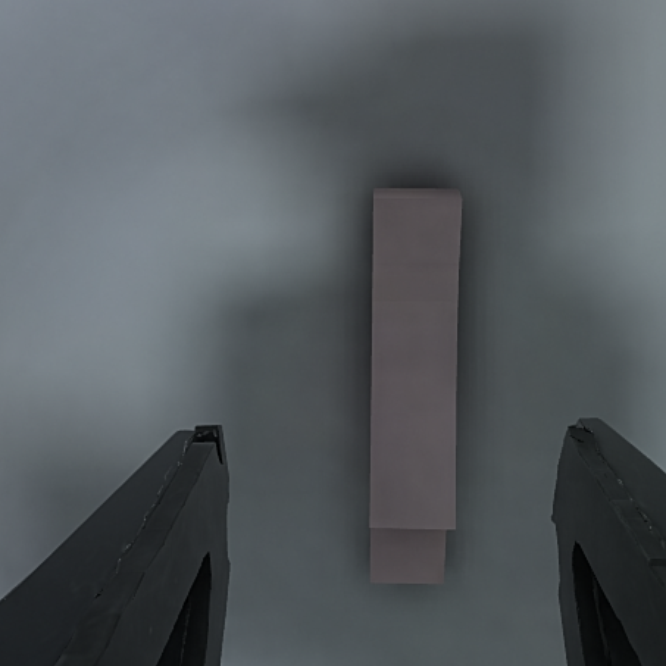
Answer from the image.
### Please identify which of the surface at <137, 518> and the pink sticky note located at <412, 250> is nearest the camera.
The surface at <137, 518>.

### How far back from the lens is the surface at <466, 115>, in millimetres?
189 mm.

### Is the gap between the camera and the surface at <181, 415> smaller than 100 mm?
No.

### the camera and the surface at <121, 153> less than 500 mm apart?
Yes.

### Please compare the surface at <158, 525> and the surface at <509, 283> and say which is nearer to the camera.
The surface at <158, 525>.

